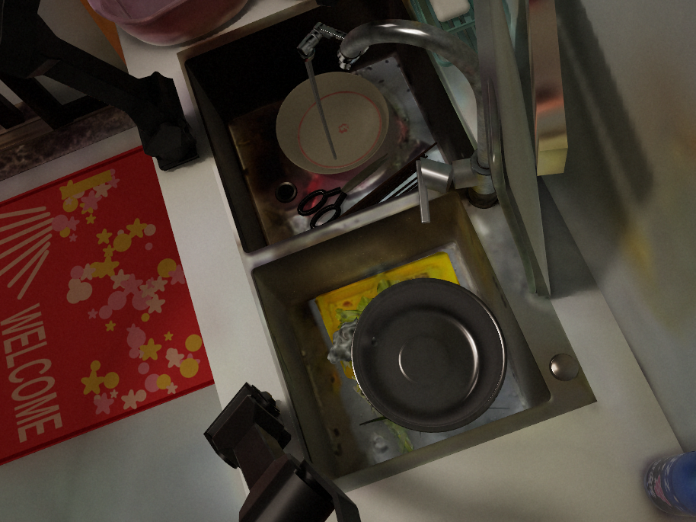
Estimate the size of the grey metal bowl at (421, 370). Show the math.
Actual size: about 23.3 cm
Edge pixels: (351, 355), (506, 355)
Size in the image = 506 - 351 = 155 px
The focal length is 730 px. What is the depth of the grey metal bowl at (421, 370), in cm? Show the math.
Depth = focal length * actual size / size in the image = 730 * 23.3 / 155 = 109.7 cm
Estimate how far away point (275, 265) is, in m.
1.086
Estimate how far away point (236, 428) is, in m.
0.836
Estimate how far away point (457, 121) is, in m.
1.115
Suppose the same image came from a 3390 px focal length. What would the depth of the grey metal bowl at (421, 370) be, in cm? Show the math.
Depth = focal length * actual size / size in the image = 3390 * 23.3 / 155 = 509.6 cm
